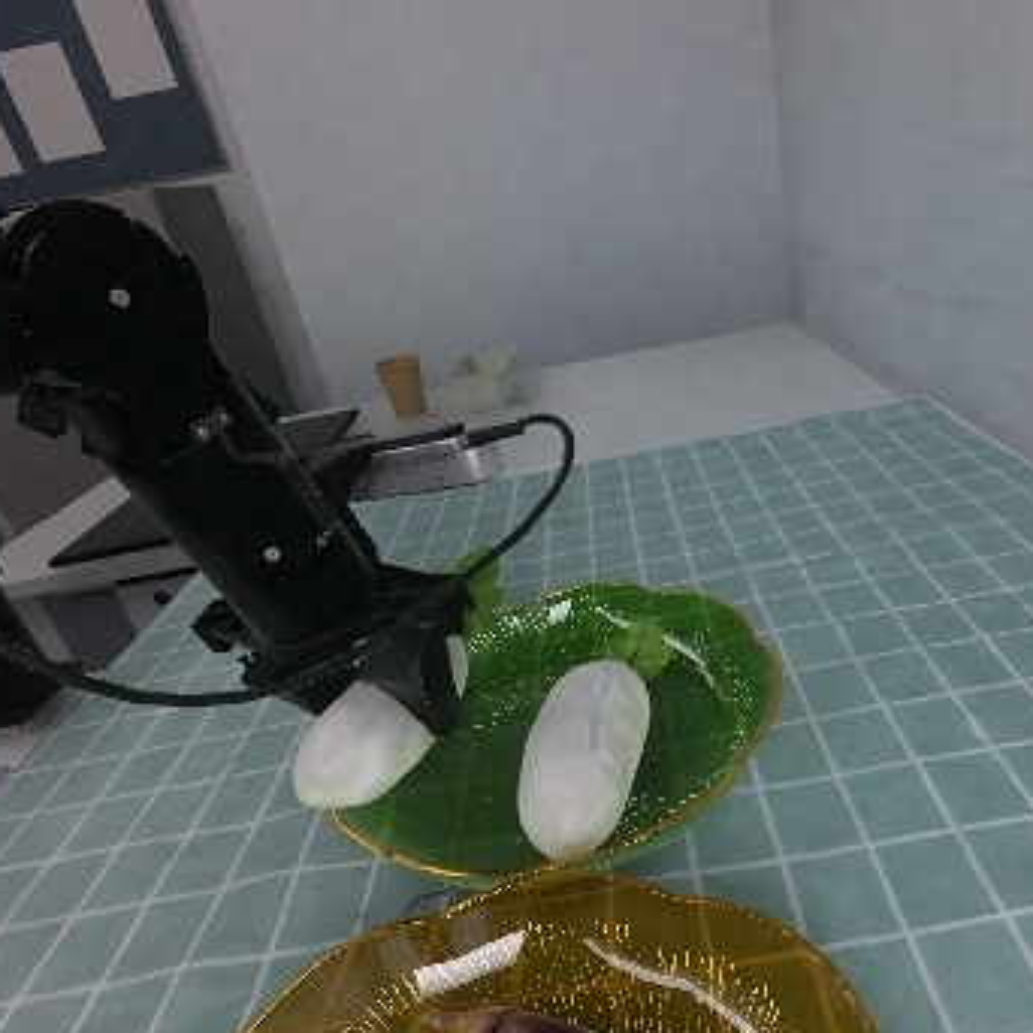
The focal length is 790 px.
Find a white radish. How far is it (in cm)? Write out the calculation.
Position in the image: (363, 762)
Edge pixels: (317, 719), (386, 788)
Span in pixels = sqrt((386 - 317)**2 + (788 - 719)**2) = 98 px
True span ~ 4.5 cm
Depth = focal length * true span / span in pixels = 790 * 4.5 / 98 = 36.3 cm
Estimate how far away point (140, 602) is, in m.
1.04
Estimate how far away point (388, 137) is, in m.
1.33
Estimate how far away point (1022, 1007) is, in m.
0.28
